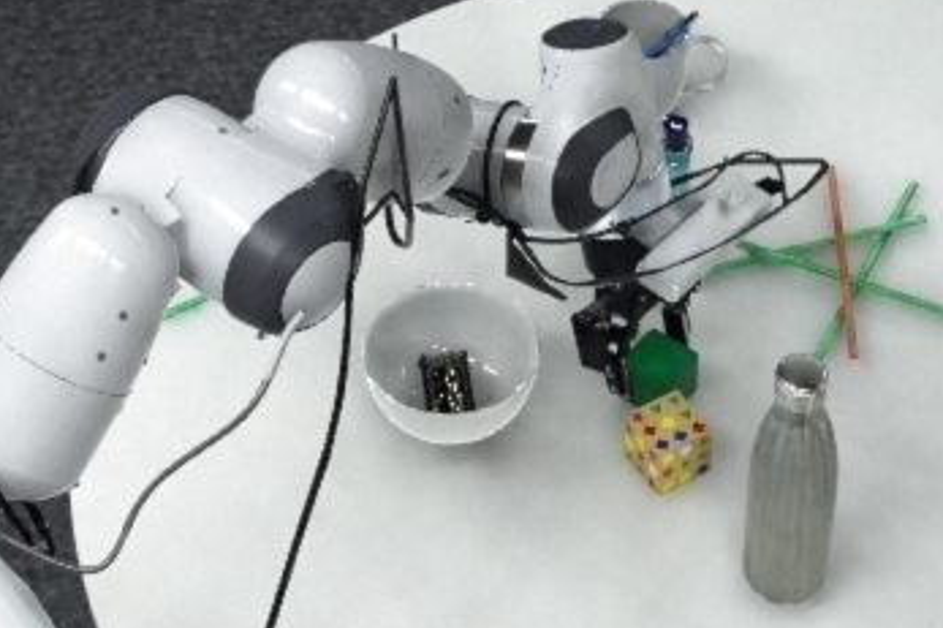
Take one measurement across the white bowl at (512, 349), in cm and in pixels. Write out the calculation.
Actual span ≈ 15.1 cm
Opposite edges: (362, 362), (537, 362)
Span in the image = 537 - 362 = 175 px
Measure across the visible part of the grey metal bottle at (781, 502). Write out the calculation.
Actual span ≈ 7.0 cm
Opposite edges: (745, 500), (836, 507)
Span in the image = √((836 - 745)² + (507 - 500)²) = 91 px
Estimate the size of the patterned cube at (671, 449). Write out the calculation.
Actual span ≈ 7.3 cm
Opposite edges: (648, 402), (687, 480)
Span in the image = √((687 - 648)² + (480 - 402)²) = 87 px
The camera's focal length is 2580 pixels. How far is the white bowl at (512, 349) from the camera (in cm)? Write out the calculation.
Depth = focal length × actual span / span in the image = 2580 × 15.1 / 175 = 222.6 cm
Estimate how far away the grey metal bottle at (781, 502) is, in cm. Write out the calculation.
Depth = focal length × actual span / span in the image = 2580 × 7.0 / 91 = 198.5 cm
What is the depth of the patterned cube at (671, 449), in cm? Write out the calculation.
Depth = focal length × actual span / span in the image = 2580 × 7.3 / 87 = 216.5 cm
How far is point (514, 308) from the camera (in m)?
2.235
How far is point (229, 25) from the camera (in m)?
3.783
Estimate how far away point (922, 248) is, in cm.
235.2
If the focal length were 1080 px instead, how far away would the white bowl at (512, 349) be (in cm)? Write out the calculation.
Depth = focal length × actual span / span in the image = 1080 × 15.1 / 175 = 93.2 cm
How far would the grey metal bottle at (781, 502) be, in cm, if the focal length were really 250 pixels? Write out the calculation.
Depth = focal length × actual span / span in the image = 250 × 7.0 / 91 = 19.2 cm
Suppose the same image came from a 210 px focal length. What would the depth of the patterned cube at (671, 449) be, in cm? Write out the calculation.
Depth = focal length × actual span / span in the image = 210 × 7.3 / 87 = 17.6 cm
